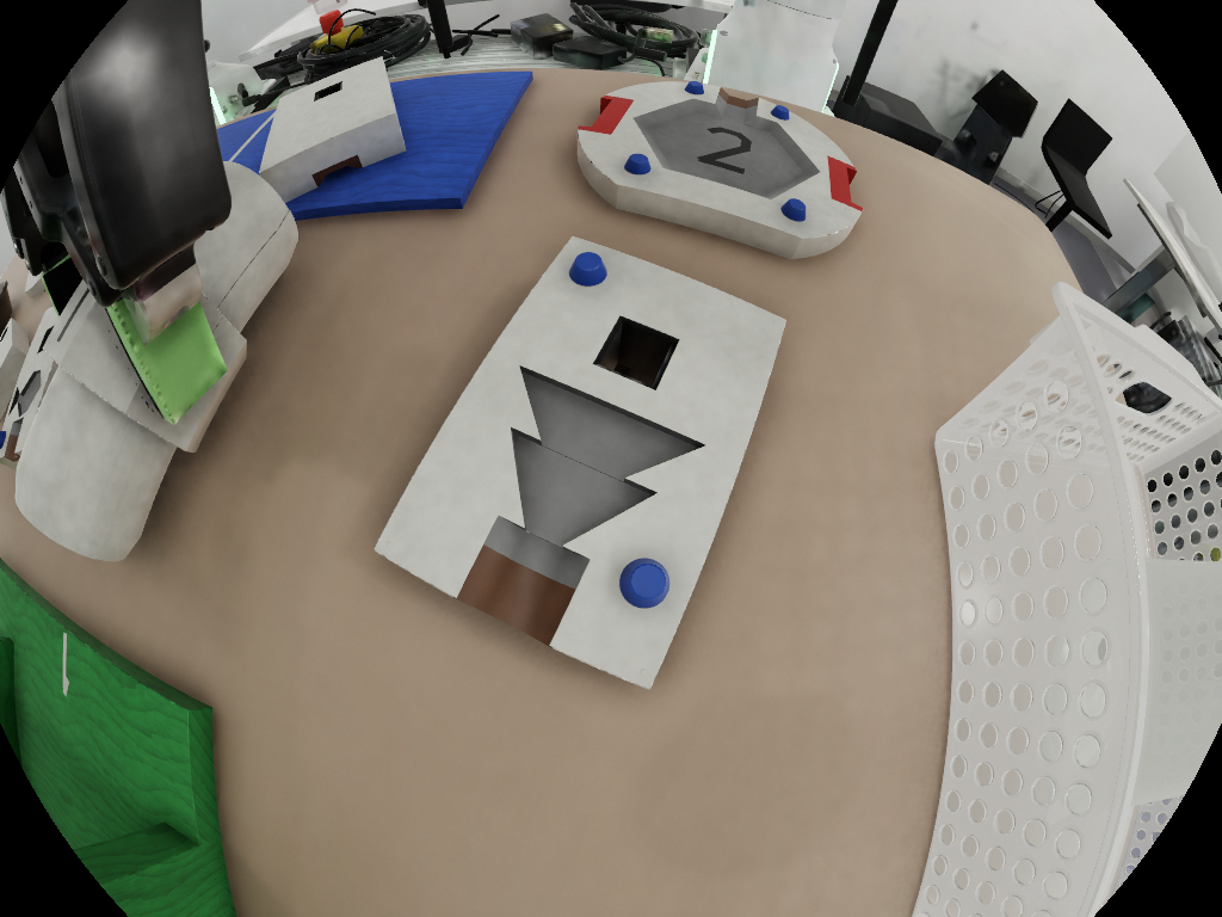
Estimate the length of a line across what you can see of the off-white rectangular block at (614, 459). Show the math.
True size ≈ 6.6 cm
Edge pixels: (463, 392), (724, 508)
Size in pixels = √((724 - 463)² + (508 - 392)²) = 286 px
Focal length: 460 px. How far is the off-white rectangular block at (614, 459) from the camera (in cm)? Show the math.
Depth = focal length · true size / size in pixels = 460 · 6.6 / 286 = 10.6 cm
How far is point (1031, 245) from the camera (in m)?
0.193
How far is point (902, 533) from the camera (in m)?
0.121
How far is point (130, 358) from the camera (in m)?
0.064
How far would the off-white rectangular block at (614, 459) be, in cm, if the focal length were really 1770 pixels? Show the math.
Depth = focal length · true size / size in pixels = 1770 · 6.6 / 286 = 40.8 cm
